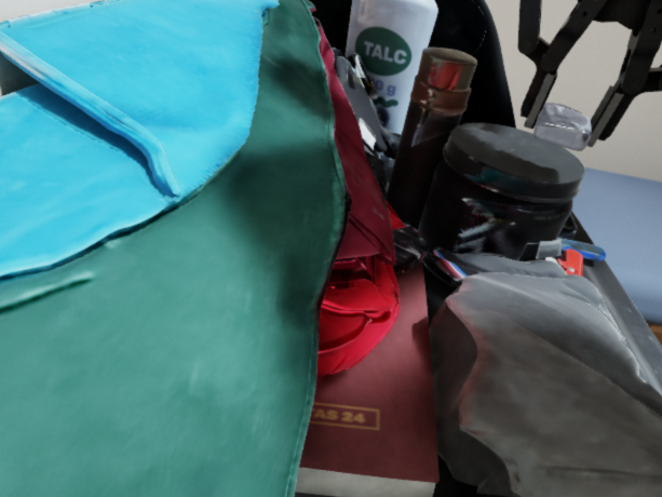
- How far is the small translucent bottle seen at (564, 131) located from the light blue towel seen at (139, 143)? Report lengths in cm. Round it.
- 25 cm
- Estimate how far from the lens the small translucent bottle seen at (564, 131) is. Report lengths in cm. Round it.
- 25 cm
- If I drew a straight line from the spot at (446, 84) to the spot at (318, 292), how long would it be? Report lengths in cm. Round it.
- 25 cm
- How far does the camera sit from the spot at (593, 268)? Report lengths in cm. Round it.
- 43 cm
